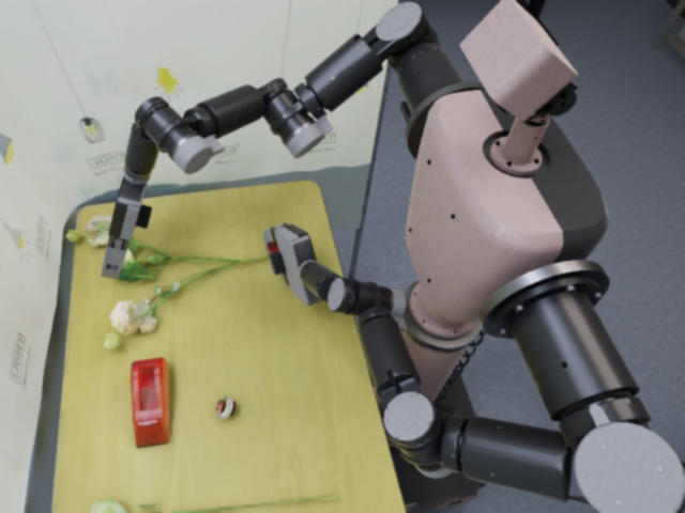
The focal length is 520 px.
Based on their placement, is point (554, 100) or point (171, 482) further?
point (171, 482)

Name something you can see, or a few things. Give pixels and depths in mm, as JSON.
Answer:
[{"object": "cream rose", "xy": [131, 266], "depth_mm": 1155}, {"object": "red tape dispenser", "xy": [157, 434], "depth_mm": 960}, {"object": "peony spray", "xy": [94, 234], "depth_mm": 1173}]

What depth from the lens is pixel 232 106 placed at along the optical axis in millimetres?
885

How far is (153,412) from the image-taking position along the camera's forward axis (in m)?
0.959

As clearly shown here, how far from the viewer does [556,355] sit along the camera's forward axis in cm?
59.6

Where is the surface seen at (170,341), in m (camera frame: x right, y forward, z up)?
(-0.360, 1.088, -0.178)

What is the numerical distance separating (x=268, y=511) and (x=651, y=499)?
2.114 feet

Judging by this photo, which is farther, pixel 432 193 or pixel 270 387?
pixel 270 387

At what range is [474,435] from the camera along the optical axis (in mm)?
674

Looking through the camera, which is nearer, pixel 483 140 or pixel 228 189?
pixel 483 140

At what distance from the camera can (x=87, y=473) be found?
92.8 cm

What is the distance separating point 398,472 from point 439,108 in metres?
1.078

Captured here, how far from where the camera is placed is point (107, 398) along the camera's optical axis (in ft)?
3.310

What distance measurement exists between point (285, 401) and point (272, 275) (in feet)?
0.993

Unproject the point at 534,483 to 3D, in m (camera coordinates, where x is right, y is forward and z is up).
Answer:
(0.231, 0.625, -0.274)

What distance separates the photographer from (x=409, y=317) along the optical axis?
1.017 m

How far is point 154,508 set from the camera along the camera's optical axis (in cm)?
90.4

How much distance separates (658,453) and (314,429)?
0.643 metres
